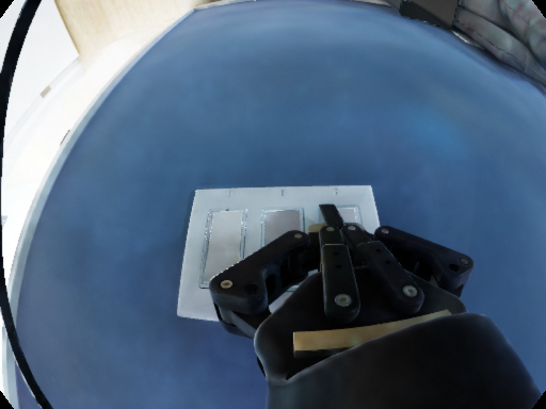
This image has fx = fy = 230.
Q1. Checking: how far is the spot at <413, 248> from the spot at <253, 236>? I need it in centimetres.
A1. 11.5cm.

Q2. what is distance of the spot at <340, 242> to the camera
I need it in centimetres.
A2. 10.8cm.

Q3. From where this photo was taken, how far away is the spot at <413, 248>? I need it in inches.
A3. 3.9in.

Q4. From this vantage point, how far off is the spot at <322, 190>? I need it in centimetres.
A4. 19.1cm.

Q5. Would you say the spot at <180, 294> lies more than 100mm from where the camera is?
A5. Yes.

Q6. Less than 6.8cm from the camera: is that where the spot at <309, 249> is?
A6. No.

